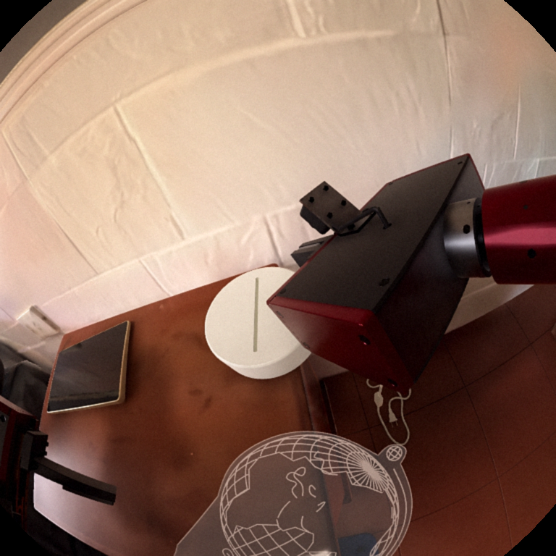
> Camera distance of the white lamp cord at 376,394? Use a full sentence.
The white lamp cord at 376,394 appears at a camera distance of 44.1 centimeters.
> Of the black tablet at 90,360 and the spot at pixel 294,256, which one is farther from the camera? Use a full sentence.
Of the spot at pixel 294,256 and the black tablet at 90,360, the one sitting further away is the black tablet at 90,360.
> How far away does the spot at pixel 293,281 sit from the point where this was shot? Use a full sentence.
The range from the camera to the spot at pixel 293,281 is 14.2 centimeters.
